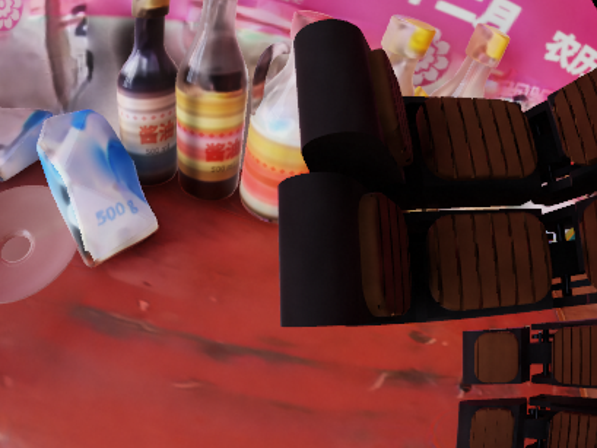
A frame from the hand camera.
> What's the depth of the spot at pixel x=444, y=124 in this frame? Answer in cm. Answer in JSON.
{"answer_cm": 6.8}
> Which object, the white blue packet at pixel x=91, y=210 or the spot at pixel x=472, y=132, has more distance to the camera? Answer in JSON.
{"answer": "white blue packet at pixel x=91, y=210"}
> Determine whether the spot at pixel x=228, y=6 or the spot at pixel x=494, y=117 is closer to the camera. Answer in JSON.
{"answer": "spot at pixel x=494, y=117"}
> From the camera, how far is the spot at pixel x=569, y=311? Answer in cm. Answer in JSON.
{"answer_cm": 42.8}
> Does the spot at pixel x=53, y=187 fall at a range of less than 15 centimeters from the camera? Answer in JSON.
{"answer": false}
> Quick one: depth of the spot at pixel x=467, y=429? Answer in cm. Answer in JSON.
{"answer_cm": 10.9}
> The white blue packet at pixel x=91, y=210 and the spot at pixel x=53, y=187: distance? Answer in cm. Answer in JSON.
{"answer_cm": 4.7}
